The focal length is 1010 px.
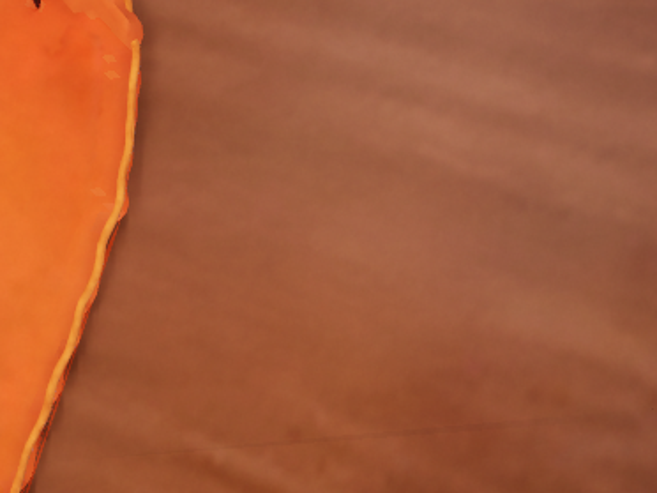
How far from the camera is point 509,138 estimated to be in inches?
7.14

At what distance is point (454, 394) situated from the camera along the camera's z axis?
0.567 feet

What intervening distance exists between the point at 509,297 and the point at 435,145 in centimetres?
3.0

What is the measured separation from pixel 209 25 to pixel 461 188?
55 millimetres

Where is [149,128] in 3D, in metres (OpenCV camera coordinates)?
(-0.032, -0.021, 0.179)

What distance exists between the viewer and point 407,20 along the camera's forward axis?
18.5 centimetres

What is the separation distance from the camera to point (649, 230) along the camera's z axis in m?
0.179

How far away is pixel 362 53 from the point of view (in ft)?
0.601

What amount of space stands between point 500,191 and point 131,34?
0.071 m

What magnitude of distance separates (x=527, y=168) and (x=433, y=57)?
1.03 inches

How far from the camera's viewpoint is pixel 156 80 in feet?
0.593

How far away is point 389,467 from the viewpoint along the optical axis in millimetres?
170

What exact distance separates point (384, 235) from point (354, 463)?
3.9cm

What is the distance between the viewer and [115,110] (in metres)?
0.175

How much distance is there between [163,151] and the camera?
0.585ft

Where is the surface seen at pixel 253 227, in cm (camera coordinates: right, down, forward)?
(-1.3, -0.3, 17.7)

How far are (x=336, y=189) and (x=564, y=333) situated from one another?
0.046 m

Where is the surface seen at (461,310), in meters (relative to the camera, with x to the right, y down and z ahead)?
(0.023, 0.011, 0.175)
